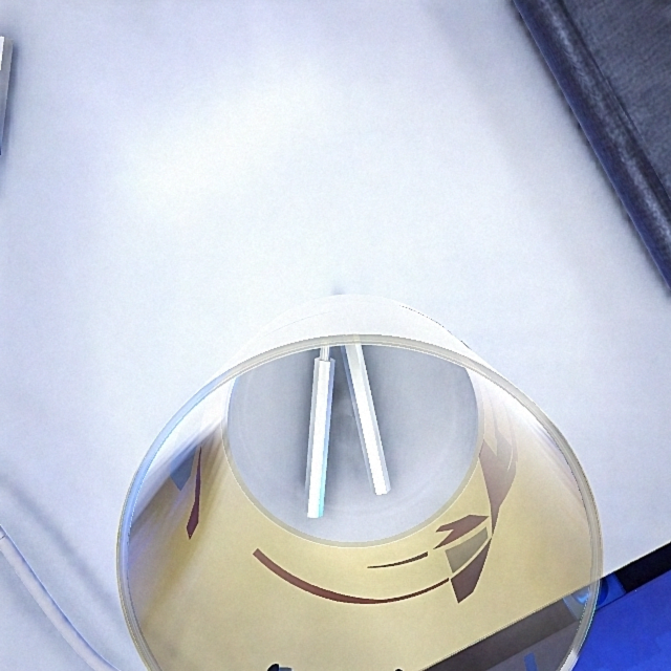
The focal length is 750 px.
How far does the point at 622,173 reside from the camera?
0.597 feet

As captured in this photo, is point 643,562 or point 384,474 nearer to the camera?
point 384,474

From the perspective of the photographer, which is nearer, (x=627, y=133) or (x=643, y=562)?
(x=627, y=133)

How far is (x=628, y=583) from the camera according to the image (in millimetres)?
863

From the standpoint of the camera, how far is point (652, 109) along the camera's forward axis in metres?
0.17

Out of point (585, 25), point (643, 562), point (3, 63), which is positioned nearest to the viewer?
point (585, 25)

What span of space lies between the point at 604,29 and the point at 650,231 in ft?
0.16

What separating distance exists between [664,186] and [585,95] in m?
0.03

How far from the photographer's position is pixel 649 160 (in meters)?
0.18

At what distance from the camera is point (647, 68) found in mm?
174

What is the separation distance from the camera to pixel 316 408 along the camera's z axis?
0.20m

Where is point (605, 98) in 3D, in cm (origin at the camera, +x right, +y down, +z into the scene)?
(6.3, -5.6, 17.7)

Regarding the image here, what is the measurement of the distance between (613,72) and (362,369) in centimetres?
9.4

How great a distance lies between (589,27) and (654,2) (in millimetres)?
16

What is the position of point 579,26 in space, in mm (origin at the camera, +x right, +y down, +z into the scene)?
(56, -71, 173)

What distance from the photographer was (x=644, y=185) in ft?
0.59

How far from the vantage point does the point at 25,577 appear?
0.20m

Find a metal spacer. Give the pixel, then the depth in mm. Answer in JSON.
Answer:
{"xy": [366, 425], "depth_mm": 204}
